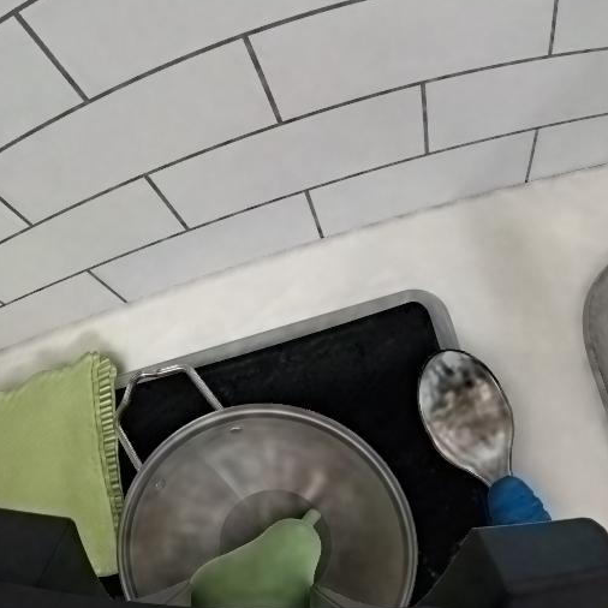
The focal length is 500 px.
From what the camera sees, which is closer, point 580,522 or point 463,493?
point 580,522

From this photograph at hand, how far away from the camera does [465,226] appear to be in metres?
0.206

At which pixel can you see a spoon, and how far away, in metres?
(468, 401), 0.170 metres

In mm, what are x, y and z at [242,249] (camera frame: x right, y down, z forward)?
(-26, -24, 213)

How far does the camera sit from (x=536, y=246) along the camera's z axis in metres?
0.196

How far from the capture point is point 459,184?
0.203 m

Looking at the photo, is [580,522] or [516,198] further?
[516,198]

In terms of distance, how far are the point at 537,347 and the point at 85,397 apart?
18.8 cm

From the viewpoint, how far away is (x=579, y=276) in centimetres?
18.6

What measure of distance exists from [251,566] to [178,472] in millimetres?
44

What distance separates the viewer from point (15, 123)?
0.124 m

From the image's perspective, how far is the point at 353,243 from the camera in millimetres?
214

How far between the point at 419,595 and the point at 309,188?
152 millimetres

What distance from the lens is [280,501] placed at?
16.7cm

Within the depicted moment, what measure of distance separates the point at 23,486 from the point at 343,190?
0.189m

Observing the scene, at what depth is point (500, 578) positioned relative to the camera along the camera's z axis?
4.3 cm

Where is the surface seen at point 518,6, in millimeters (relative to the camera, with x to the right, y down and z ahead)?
(68, -91, 126)

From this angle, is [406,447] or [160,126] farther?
[406,447]
